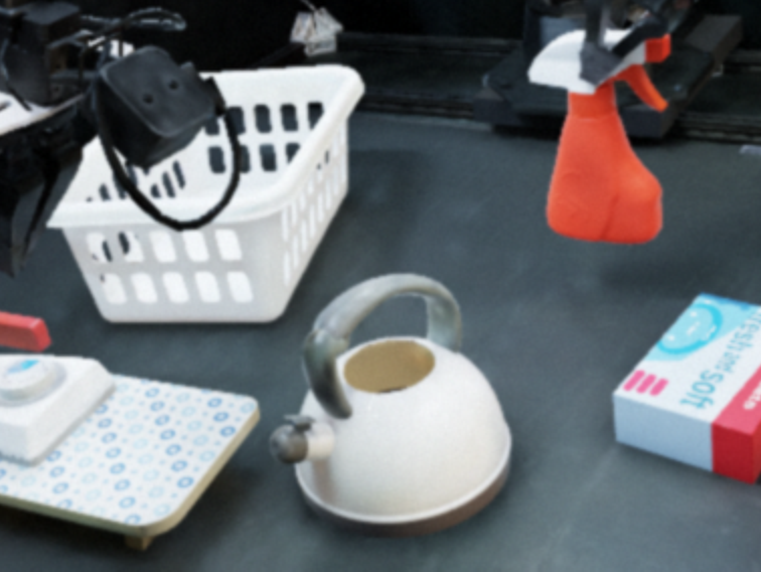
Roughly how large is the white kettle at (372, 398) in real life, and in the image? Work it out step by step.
True size ≈ 13.4 cm
Endpoints: (331, 302), (430, 533)
Size in the image = √((430 - 331)² + (533 - 302)²) = 251 px
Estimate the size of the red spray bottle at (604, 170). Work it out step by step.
True size ≈ 8.7 cm
Endpoints: (604, 116), (604, 241)
Size in the image = 241 - 116 = 125 px
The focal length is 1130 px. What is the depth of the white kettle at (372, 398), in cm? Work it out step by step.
Depth = focal length × true size / size in the image = 1130 × 13.4 / 251 = 60.3 cm
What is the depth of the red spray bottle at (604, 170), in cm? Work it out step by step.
Depth = focal length × true size / size in the image = 1130 × 8.7 / 125 = 78.6 cm
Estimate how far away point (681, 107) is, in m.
1.041
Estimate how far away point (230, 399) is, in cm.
68.3
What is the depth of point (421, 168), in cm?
105.1
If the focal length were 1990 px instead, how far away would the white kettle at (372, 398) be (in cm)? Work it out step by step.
Depth = focal length × true size / size in the image = 1990 × 13.4 / 251 = 106.2 cm
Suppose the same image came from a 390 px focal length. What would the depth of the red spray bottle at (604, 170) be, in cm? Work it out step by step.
Depth = focal length × true size / size in the image = 390 × 8.7 / 125 = 27.1 cm
